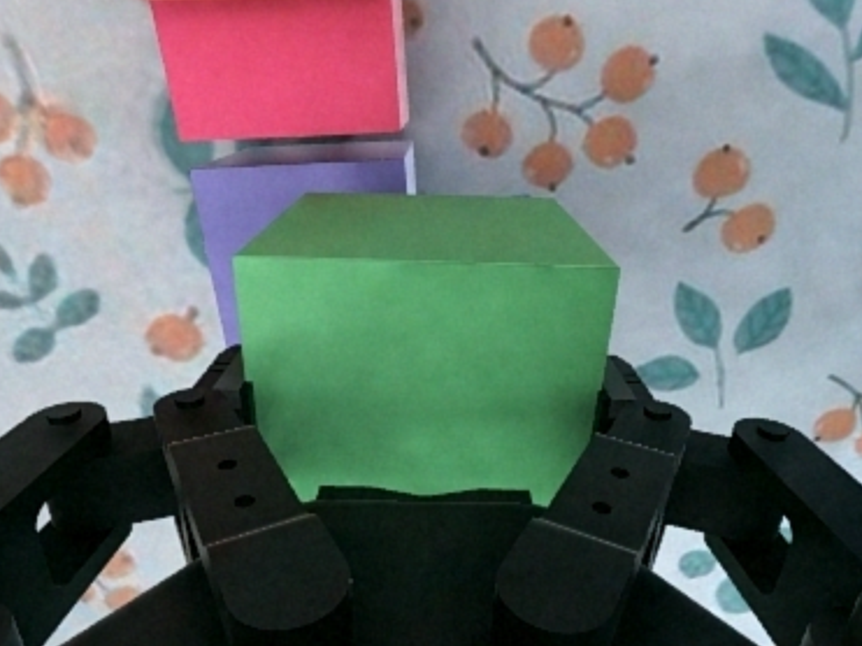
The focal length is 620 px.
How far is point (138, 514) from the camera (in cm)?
10.6
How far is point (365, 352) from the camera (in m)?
0.116
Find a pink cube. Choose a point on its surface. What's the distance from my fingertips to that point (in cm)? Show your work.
Where the fingertips would meet: at (427, 366), depth ≈ 15.4 cm
Pink cube: at (354, 73), depth ≈ 18.8 cm
Forward = object depth − fingertip depth = 18.8 − 15.4 = 3.4 cm
Right of the fingertips ≈ -2.4 cm
Down from the fingertips ≈ -9.0 cm
Straight-line distance = √(forward² + right² + down²) = √(3.4² + (-2.4)² + (-9.0)²) = 9.9 cm
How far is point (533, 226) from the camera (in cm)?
13.8
